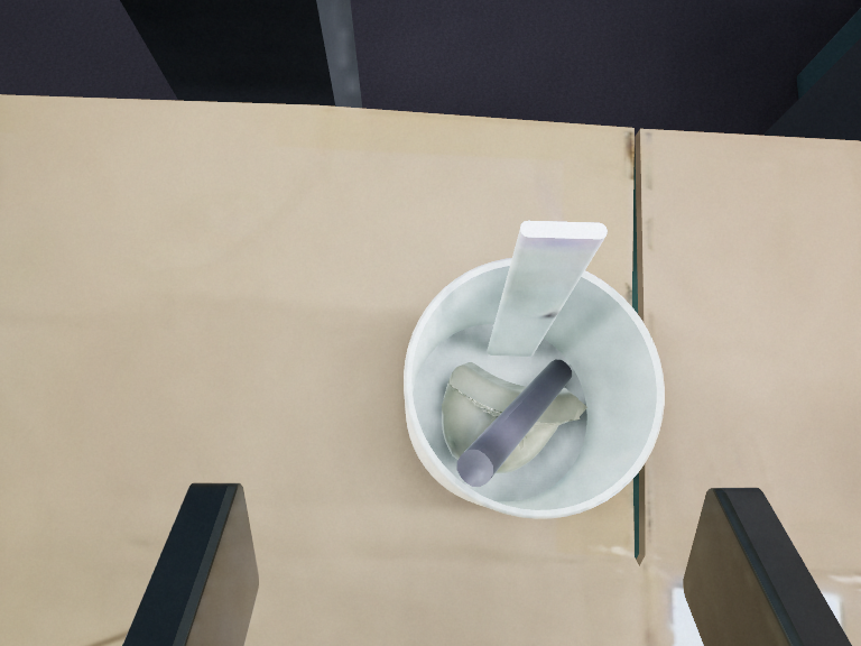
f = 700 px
Moving forward 3 in along where it's aimed, does the hand stay short of the white flat stick?

yes

Distance of the dark cylindrical rod at (508, 423) from the gripper fingertips? Tell me briefly.

Distance is 5.1 in.

What is the projected distance from the fingertips to pixel (168, 322) along the approach direction? Tell me briefly.

Estimated 7.5 in.

Is the gripper to the left of the white flat stick in the image?

yes

